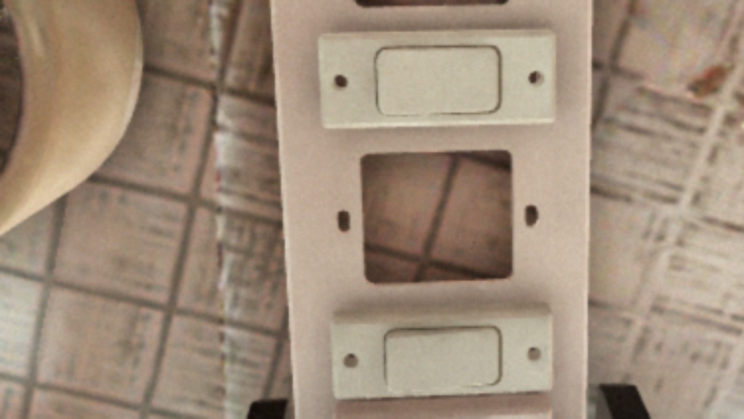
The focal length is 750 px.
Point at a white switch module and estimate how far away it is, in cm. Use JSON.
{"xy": [454, 360], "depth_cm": 19.0}
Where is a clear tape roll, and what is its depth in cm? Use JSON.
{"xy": [68, 135], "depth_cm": 16.0}
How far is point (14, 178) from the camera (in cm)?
15.1
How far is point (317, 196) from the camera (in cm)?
18.9
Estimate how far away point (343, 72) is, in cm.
17.8
